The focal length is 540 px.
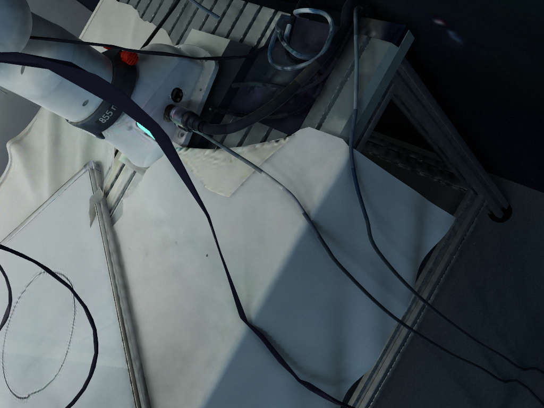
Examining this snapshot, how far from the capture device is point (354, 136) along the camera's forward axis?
741 millimetres

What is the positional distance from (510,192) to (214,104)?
82.7 cm

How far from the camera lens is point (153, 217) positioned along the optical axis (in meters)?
0.885

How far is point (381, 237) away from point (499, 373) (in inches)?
23.79

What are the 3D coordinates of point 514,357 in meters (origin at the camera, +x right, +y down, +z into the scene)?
(0.541, 0.342, 1.202)

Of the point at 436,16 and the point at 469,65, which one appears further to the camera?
the point at 469,65

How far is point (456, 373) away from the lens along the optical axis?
125.9 cm

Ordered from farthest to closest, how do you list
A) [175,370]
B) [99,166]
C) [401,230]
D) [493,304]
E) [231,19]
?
[493,304] > [99,166] > [231,19] > [401,230] > [175,370]

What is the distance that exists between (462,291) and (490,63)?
27.73 inches

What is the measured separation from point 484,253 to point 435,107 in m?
0.569

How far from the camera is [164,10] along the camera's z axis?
107.6cm

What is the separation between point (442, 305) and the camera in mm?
1327

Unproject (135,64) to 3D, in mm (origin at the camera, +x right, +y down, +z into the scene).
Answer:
(-201, -205, 791)

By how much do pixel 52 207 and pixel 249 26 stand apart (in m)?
0.515

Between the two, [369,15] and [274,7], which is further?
[274,7]

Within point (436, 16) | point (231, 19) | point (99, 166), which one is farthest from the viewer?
point (99, 166)

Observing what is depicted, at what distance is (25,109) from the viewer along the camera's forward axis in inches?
70.84

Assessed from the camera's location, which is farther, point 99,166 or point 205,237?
point 99,166

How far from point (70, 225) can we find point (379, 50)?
2.071ft

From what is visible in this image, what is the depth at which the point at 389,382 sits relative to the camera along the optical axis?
4.399ft

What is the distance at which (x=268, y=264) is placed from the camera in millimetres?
728

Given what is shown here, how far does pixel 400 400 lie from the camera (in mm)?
1312

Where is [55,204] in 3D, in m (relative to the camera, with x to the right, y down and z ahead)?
(-0.421, 0.002, 1.049)
